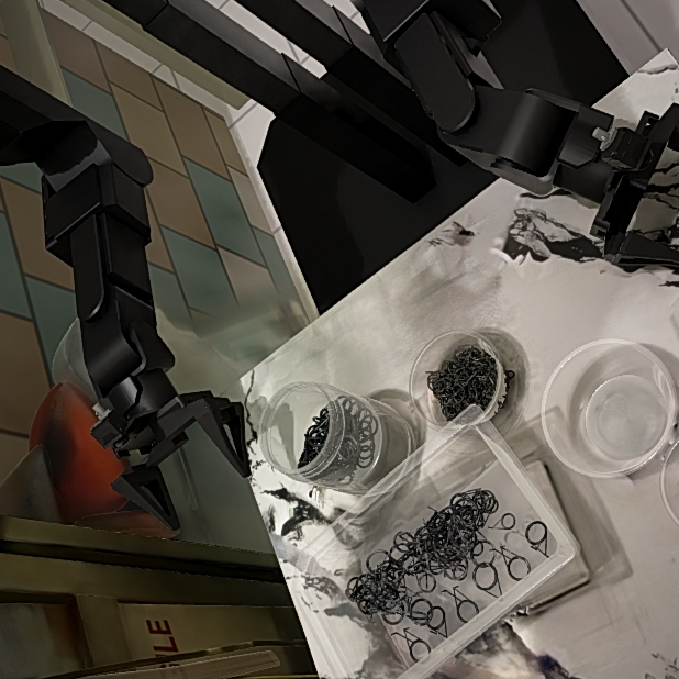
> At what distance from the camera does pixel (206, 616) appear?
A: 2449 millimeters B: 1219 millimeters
B
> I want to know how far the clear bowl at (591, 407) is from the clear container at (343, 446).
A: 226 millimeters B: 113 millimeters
A
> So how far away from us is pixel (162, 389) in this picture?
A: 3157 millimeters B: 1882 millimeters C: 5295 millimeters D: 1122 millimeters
D
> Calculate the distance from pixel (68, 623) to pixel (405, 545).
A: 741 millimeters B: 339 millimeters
B
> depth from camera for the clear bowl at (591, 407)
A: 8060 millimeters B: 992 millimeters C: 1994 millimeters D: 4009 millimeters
B
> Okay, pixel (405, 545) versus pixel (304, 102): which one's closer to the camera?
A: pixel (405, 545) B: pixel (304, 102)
A
